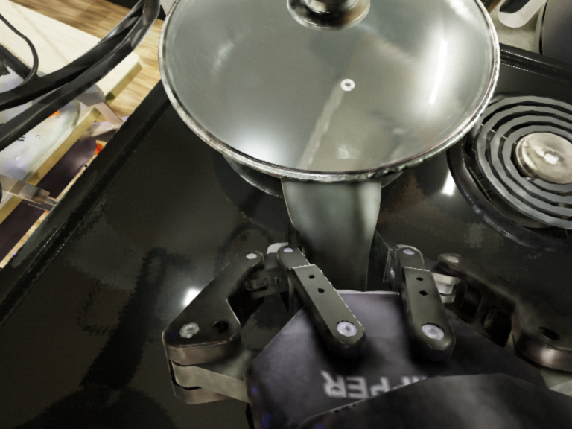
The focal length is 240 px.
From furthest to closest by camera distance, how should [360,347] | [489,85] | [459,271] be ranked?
[489,85] → [459,271] → [360,347]

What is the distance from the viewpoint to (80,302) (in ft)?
0.664

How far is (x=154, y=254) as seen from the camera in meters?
0.216

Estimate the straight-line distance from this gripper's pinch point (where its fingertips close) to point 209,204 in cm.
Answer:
12.2

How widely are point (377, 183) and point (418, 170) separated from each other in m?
0.110

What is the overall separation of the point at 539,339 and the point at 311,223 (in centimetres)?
10.2

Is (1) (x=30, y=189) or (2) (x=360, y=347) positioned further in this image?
(1) (x=30, y=189)

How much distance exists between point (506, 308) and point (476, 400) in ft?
0.258

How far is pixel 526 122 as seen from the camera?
0.818ft

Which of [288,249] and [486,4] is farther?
[486,4]

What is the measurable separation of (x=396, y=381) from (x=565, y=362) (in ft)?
0.176

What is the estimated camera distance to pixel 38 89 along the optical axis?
0.298 feet

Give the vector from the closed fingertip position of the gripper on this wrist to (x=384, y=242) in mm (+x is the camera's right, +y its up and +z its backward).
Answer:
(24, -3, 34)

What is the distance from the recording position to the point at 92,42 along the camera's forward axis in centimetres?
44.0

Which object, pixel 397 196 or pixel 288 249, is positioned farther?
pixel 397 196

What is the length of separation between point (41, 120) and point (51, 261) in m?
0.185

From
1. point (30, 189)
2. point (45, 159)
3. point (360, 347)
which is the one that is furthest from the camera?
point (45, 159)

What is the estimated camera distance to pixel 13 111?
38.1 cm

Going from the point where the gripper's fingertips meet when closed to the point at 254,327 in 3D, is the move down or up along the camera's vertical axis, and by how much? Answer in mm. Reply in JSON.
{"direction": "down", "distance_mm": 77}

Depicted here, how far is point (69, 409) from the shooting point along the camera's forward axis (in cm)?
17.8

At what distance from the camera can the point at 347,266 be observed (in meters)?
0.136

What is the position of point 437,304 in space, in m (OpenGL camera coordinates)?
(0.051, -0.030, -0.082)

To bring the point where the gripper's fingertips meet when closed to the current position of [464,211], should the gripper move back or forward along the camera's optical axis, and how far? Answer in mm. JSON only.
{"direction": "forward", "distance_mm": 56}

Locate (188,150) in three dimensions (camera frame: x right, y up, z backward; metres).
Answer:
(-0.100, 0.065, -0.251)

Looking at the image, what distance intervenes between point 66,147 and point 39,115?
394 millimetres

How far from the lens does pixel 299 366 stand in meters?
0.068

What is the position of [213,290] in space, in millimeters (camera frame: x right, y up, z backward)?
(-28, -29, -94)
